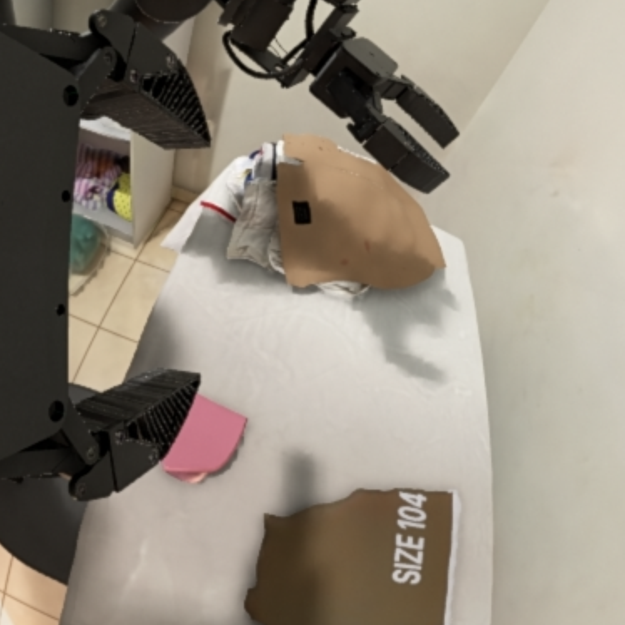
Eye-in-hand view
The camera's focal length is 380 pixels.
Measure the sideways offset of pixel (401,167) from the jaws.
Roughly 112 millimeters to the right for pixel (401,167).
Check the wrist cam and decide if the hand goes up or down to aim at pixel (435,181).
Up, in the camera frame.
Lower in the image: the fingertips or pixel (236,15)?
The fingertips are lower in the image.
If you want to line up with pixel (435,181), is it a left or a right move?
Easy: right.
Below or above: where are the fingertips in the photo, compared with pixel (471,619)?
In the photo, the fingertips are above pixel (471,619).
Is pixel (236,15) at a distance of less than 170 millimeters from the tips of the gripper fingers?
no
